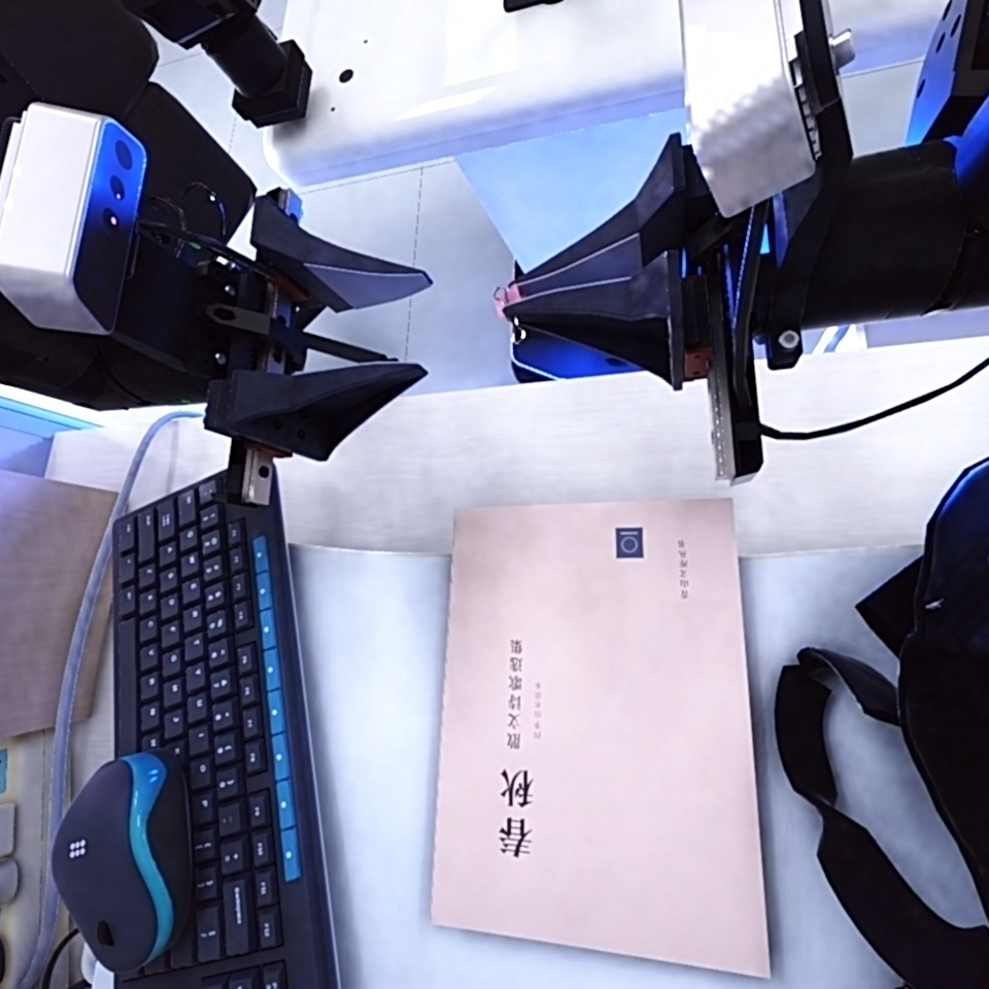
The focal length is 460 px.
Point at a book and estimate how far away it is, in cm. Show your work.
Position in the image: (540, 742)
Opposite edges: (440, 749), (752, 737)
Size in pixels = sqrt((752 - 440)^2 + (749 - 737)^2) = 312 px
True size: about 16.4 cm
Depth = focal length * true size / size in pixels = 460 * 16.4 / 312 = 24.2 cm
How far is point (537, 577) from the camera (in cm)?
26.7
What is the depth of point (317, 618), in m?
0.314
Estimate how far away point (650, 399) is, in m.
0.354
